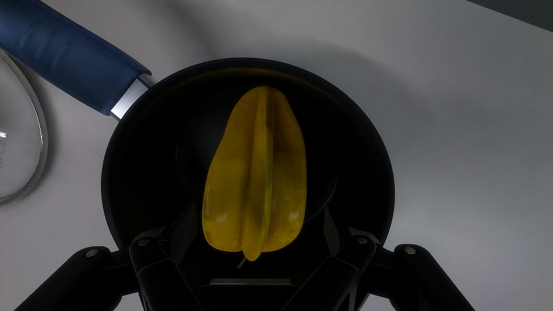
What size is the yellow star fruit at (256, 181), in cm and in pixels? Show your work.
Physical size: about 12.0 cm
Edge pixels: (247, 259), (269, 86)
Size in pixels = sqrt((269 - 247)^2 + (259 - 86)^2) = 174 px
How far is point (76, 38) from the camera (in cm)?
11.8
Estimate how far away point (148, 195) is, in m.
0.19
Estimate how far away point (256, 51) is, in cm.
20.3
